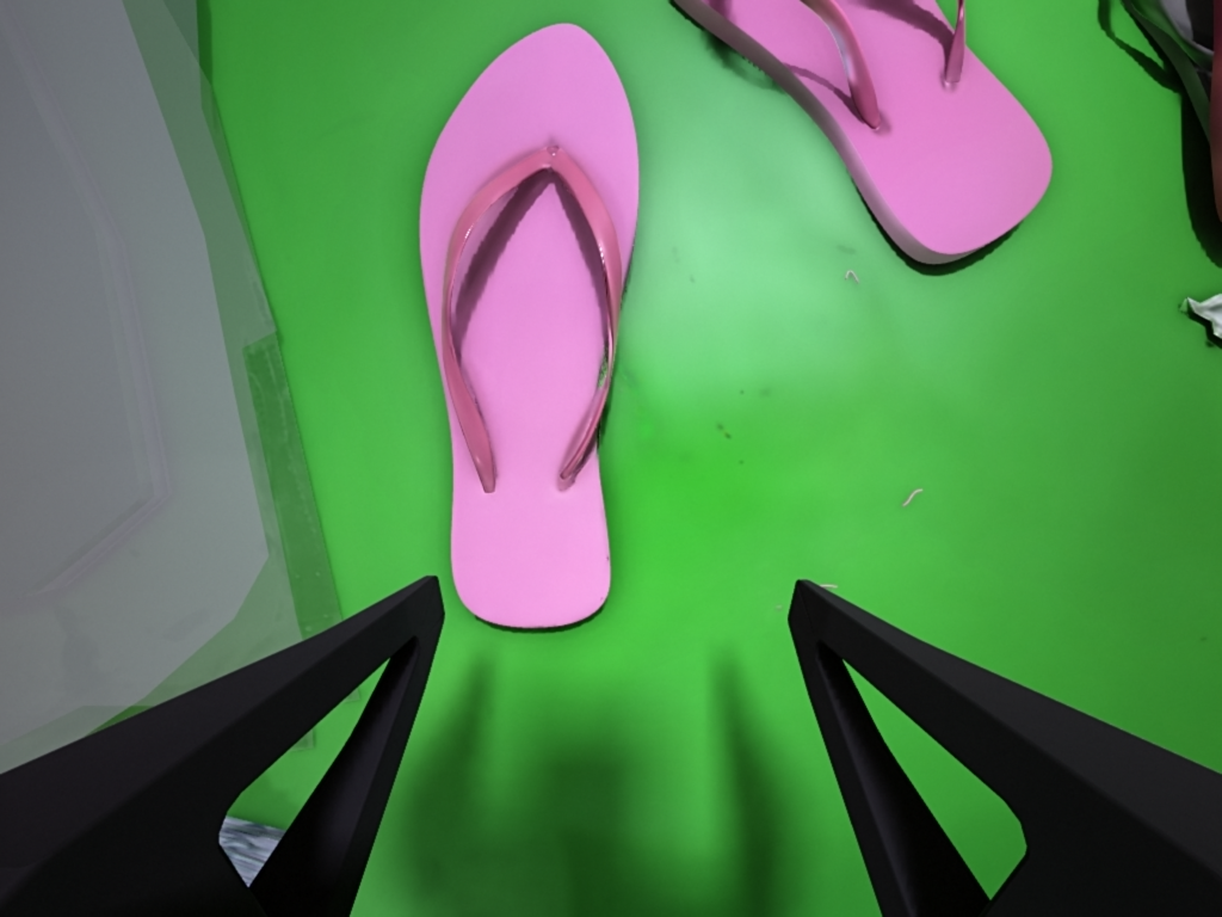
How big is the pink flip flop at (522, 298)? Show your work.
Real span ≈ 25.6 cm
Endpoints: (498, 624), (542, 28)
Span in pixels = √((542 − 498)² + (624 − 28)²) = 598 px
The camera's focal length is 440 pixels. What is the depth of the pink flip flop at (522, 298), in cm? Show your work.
Depth = focal length × real span / span in pixels = 440 × 25.6 / 598 = 18.8 cm
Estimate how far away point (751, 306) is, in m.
0.203
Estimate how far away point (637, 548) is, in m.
0.208
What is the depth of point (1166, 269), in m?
0.201
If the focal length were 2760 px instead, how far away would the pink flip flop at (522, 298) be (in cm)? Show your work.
Depth = focal length × real span / span in pixels = 2760 × 25.6 / 598 = 118.2 cm
